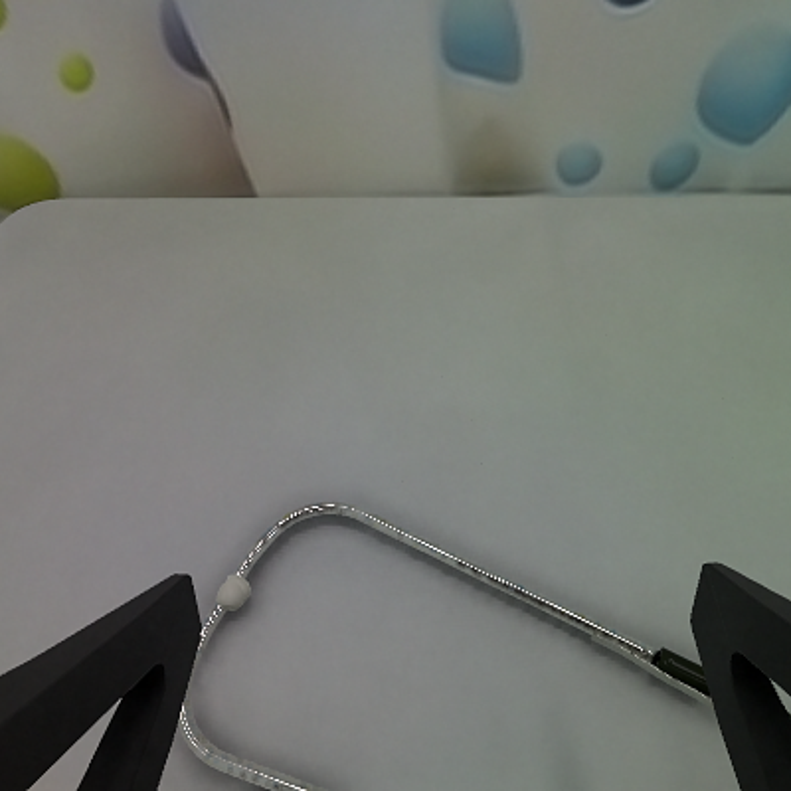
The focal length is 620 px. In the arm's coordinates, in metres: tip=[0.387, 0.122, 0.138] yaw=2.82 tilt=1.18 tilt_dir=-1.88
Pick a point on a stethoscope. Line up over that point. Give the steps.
Stethoscope: at (238, 594)
Going straight down, the gripper lands at: (445, 737)
Error right in the picture ≈ -0.067 m
Error up in the picture ≈ 0.040 m
Picture right, in the arm's axes = (cos(yaw), sin(yaw)) = (cos(2.82), sin(2.82)) = (-0.949, 0.316)
Picture up, in the arm's axes = (-sin(yaw), cos(yaw)) = (-0.316, -0.949)
Move = error right · picture right + error up · picture up = -0.067 · (-0.949, 0.316) + 0.040 · (-0.316, -0.949) = (0.051, -0.059) m
Goal = tip + move = (0.387, 0.122) + (0.051, -0.059) = (0.438, 0.063) m
Length of the move = √(0.051² + (-0.059)²) = 0.078 m
Lined up before moving (within 0.02 m)? 0.078 ≥ 0.02, so no
